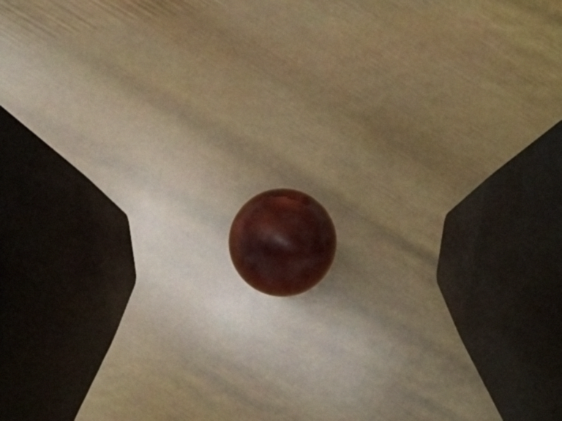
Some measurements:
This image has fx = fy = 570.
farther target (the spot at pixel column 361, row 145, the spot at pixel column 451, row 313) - The spot at pixel column 361, row 145.
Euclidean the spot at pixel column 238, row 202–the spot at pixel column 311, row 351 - 4.6 cm.
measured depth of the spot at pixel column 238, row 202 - 16.0 cm.
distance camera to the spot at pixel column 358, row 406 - 15.3 cm.
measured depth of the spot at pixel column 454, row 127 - 16.3 cm.
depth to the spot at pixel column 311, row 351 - 15.5 cm.
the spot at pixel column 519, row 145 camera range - 16.3 cm.
